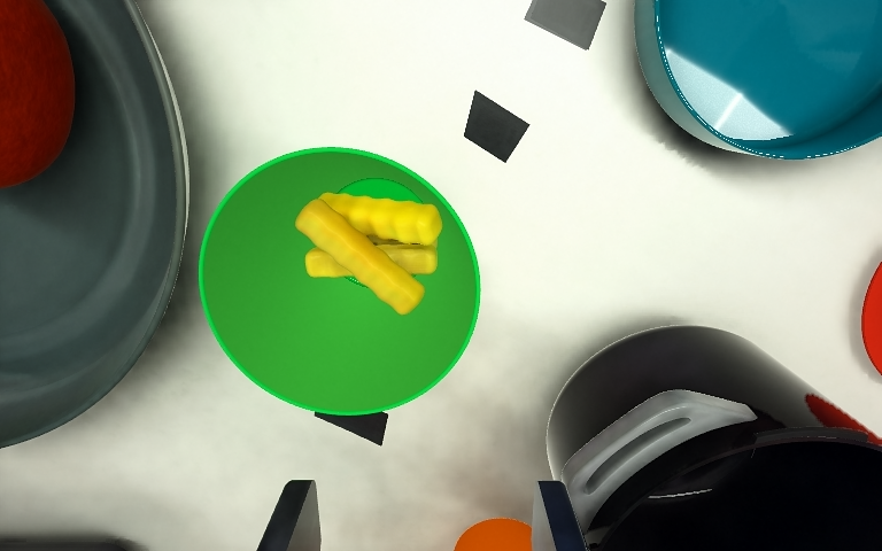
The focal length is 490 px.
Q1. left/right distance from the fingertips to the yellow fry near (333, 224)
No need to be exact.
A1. Best guess: 3 centimetres left.

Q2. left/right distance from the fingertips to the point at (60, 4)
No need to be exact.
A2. Best guess: 14 centimetres left.

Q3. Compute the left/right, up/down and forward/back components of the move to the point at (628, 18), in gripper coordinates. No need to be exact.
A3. It's 8 centimetres right, 13 centimetres up and 11 centimetres forward.

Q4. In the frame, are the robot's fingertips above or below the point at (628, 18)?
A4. In the frame, the robot's fingertips are below the point at (628, 18).

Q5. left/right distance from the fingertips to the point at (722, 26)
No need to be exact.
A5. Best guess: 11 centimetres right.

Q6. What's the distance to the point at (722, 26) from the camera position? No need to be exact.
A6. The point at (722, 26) sits about 18 centimetres away.

